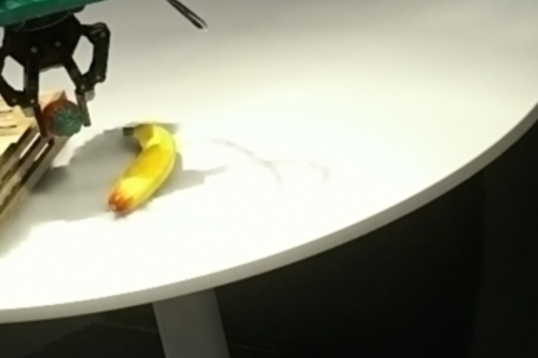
gripper opening for the red strawberry:
0.04 metres
depth of the red strawberry:
2.23 metres
distance from the red strawberry at (56,121) to the yellow banana at (147,162):
0.11 metres
